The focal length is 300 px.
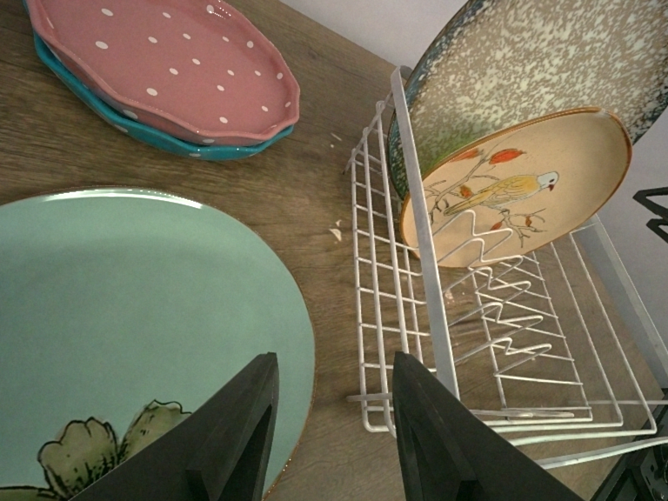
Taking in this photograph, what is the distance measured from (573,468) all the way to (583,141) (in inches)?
14.73

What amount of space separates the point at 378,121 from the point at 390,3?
0.373 meters

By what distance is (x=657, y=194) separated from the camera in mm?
448

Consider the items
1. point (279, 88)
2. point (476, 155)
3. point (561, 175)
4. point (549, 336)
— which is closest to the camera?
point (476, 155)

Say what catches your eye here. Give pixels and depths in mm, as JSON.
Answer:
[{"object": "white wire dish rack", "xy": [425, 245], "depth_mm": 176}]

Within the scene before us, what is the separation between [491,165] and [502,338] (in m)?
0.144

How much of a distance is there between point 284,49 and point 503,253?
37.4 centimetres

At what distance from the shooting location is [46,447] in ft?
0.455

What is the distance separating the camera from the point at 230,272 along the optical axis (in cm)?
21.7

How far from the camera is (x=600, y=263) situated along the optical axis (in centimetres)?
75.1

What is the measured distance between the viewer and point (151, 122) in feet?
0.680

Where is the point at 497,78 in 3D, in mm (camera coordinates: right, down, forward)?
(145, -150, 258)

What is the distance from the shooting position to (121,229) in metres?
0.189

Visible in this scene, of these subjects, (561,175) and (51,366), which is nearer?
(51,366)

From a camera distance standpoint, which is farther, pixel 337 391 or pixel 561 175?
pixel 561 175

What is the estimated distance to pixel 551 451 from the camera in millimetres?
337

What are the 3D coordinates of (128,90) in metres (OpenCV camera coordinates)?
(-0.141, -0.110, 0.212)

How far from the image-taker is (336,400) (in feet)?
0.748
